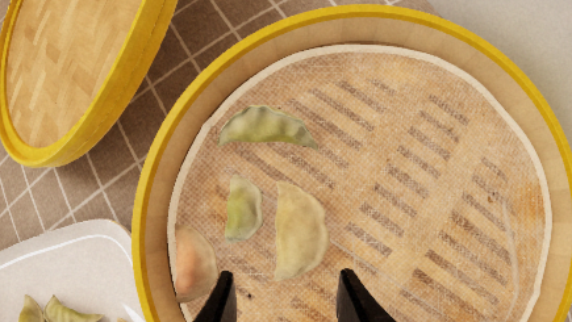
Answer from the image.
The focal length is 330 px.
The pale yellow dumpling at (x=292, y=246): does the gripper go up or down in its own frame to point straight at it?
down
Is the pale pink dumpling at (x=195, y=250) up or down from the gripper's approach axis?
down
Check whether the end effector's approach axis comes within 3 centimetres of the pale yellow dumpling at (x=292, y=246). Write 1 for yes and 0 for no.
1
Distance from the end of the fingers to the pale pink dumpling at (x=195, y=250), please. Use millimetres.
71 millimetres
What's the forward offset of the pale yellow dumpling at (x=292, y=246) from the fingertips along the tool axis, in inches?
1.5 inches
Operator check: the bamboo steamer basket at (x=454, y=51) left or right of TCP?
right
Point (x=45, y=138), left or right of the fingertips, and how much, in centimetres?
18.2 centimetres to the left
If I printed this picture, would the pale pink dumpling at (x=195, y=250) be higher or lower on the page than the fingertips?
higher
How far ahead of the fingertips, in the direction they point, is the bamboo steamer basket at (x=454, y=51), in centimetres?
9.7 centimetres
